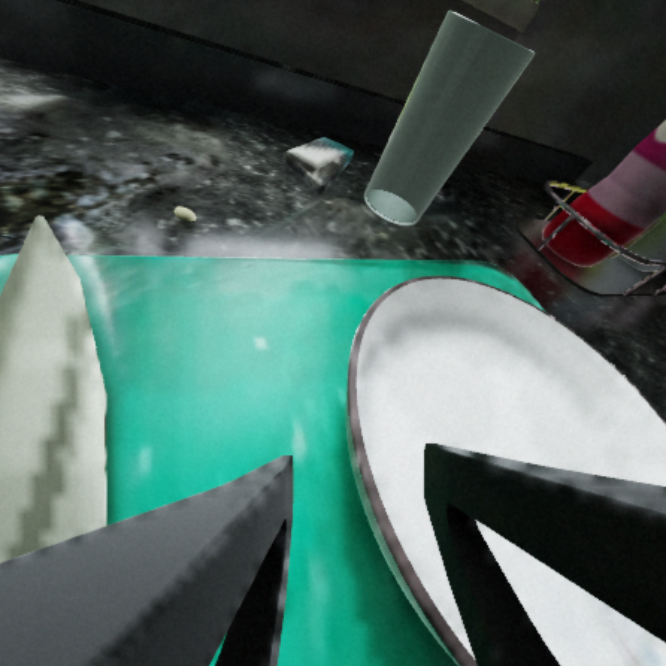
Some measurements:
Please report the left/right offset of the glass seen at (478, 60) from the gripper.
A: right: 93mm
B: left: 93mm
A
Looking at this photo, what's the depth of the small flat box seen at (303, 159)?
A: 303mm
B: 198mm
C: 130mm
A
Along the approach axis only, how far from the fingertips to the glass seen at (478, 60)?
A: 96mm
B: 66mm
C: 140mm
C
If you want to line up with point (386, 387), is it a left or a right move?
A: right
B: left
A
In the tool frame, what is the left/right and up/down move toward the small flat box seen at (303, 159)?
A: left: 27mm; up: 166mm
B: right: 27mm; down: 166mm
C: left: 27mm; down: 166mm
D: right: 27mm; up: 166mm
A
I need the approach-axis distance from the fingertips to point (386, 387).
A: 162mm
B: 48mm
C: 88mm
C
how much further forward from the gripper tips to point (366, 302)
A: 134mm
B: 76mm
A
How far do I need to slide sideways to line up with point (366, 302)?
A: right: 20mm
B: left: 20mm
A
